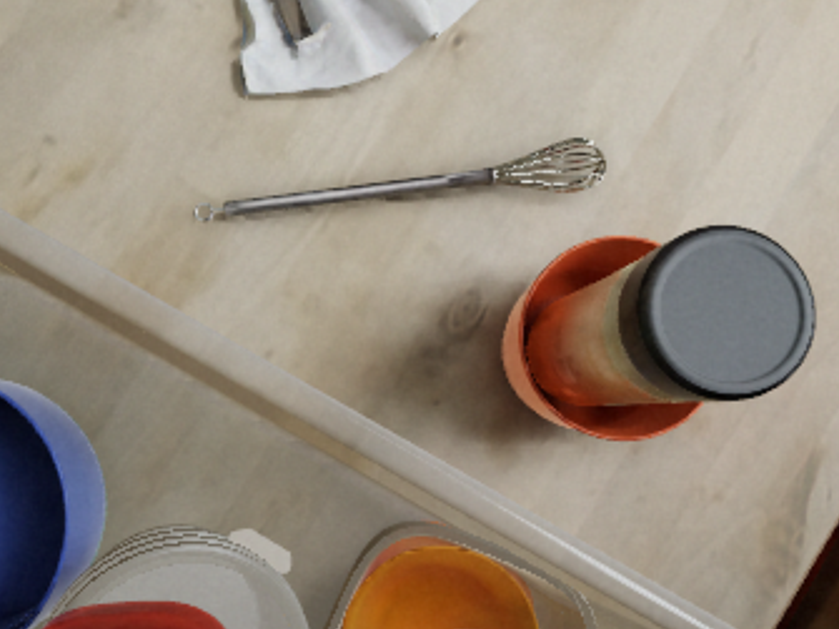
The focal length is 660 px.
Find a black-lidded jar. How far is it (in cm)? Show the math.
Position in the image: (562, 342)
Edges: (578, 291), (613, 405)
Size in pixels = √((613 − 578)² + (405 − 291)²) = 119 px
Actual size ≈ 4.3 cm
Distance = focal length × actual size ÷ size in pixels = 660 × 4.3 ÷ 119 = 23.8 cm
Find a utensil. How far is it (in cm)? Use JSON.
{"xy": [286, 1], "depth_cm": 29.3}
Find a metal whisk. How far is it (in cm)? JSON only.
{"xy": [319, 196], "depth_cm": 28.5}
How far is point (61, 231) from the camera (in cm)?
29.3
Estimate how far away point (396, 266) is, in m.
0.29
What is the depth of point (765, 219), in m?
0.29
